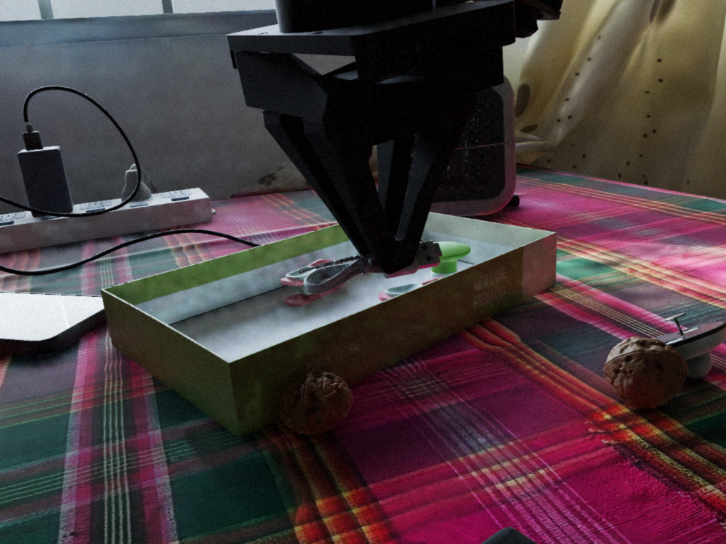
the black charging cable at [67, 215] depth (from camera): 0.63 m
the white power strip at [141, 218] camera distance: 0.67 m
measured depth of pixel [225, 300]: 0.43 m
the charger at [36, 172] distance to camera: 0.64 m
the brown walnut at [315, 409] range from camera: 0.27 m
